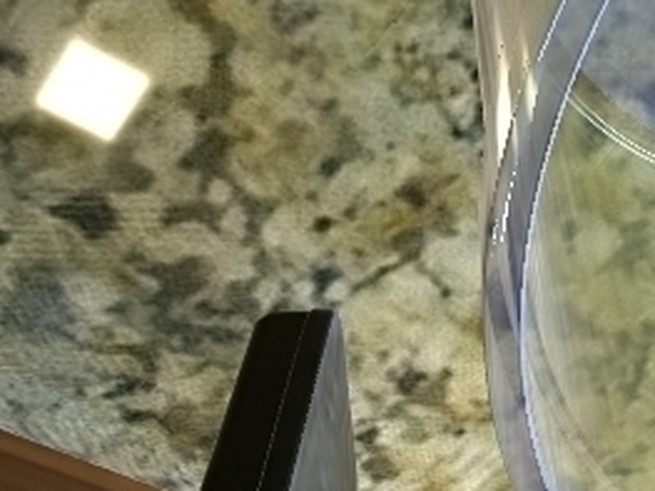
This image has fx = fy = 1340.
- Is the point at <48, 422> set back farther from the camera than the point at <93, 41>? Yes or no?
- Yes
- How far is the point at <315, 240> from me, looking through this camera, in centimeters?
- 22.2 centimetres
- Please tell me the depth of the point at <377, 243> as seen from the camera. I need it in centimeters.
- 22.2 centimetres
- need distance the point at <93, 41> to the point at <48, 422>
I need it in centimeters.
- 7.3 centimetres
